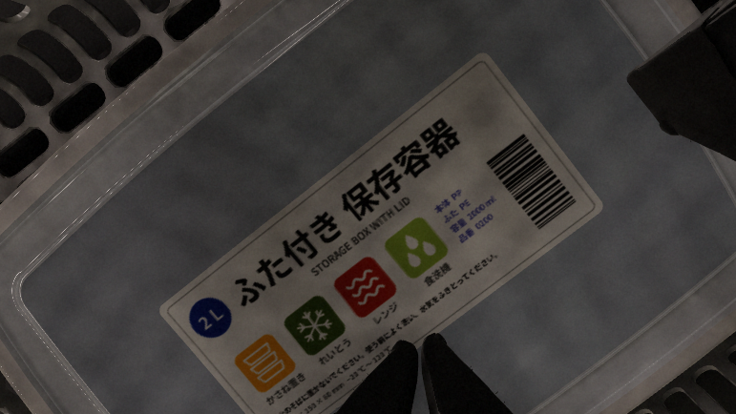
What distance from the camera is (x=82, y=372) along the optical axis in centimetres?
16.4

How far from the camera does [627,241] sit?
5.79 inches

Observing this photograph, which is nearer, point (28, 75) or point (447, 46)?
point (447, 46)

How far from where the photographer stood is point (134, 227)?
15.7 centimetres

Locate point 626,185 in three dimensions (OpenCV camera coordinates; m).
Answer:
(0.069, -0.006, 0.145)

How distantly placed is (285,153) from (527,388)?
0.092 m

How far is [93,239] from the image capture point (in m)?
0.158

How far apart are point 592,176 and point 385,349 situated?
0.073m

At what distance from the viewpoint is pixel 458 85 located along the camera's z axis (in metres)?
0.144

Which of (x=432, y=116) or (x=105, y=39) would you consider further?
(x=105, y=39)

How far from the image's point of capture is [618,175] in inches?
5.69

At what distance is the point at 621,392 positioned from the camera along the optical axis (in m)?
0.153

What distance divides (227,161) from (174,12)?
0.103m

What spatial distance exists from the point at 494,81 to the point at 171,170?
8.8cm

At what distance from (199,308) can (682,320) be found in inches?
5.21

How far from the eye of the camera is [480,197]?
0.486 feet

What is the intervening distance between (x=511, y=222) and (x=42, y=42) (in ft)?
0.675

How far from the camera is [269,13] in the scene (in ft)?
0.478

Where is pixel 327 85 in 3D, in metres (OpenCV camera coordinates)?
(-0.010, -0.031, 0.147)

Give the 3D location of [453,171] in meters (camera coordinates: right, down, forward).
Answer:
(0.023, -0.009, 0.148)
